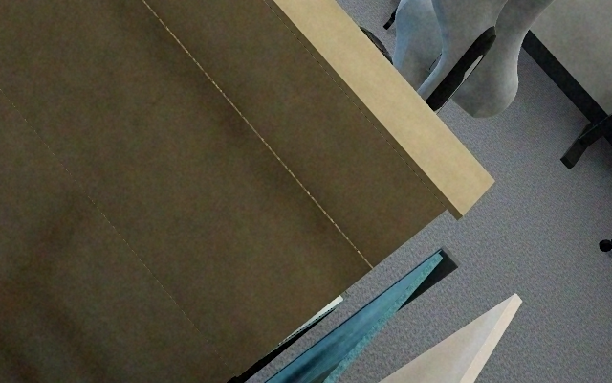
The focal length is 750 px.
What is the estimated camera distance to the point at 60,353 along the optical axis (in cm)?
123.7

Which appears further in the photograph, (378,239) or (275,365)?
(275,365)

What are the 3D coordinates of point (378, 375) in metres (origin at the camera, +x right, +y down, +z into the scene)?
(0.207, 0.527, 2.147)

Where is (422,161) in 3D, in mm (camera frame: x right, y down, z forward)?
(124, -32, 797)

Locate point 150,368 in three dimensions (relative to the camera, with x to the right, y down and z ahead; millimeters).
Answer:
(-234, 266, 1129)

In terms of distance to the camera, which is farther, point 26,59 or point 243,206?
point 26,59

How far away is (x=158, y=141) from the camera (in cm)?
96.2

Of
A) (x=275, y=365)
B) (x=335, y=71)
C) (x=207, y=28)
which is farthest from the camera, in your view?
(x=275, y=365)

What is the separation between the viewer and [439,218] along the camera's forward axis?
9.292ft

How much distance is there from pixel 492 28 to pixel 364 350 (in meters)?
1.373

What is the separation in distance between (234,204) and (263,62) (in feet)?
0.618

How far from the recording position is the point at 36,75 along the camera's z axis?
103.6 cm

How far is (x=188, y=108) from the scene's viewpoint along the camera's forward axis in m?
0.917

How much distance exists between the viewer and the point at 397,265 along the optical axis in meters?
2.505

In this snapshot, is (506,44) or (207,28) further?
(506,44)

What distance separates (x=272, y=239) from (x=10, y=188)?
48.0 centimetres

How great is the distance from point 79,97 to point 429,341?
5.407 ft

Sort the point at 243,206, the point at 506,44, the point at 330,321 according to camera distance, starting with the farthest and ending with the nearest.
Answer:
the point at 330,321
the point at 506,44
the point at 243,206

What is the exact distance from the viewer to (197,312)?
1.034 m

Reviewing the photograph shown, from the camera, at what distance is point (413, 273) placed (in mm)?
1280

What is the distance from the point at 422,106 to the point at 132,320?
54.4 cm

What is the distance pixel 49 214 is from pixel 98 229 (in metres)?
0.099

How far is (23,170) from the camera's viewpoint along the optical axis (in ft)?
3.685
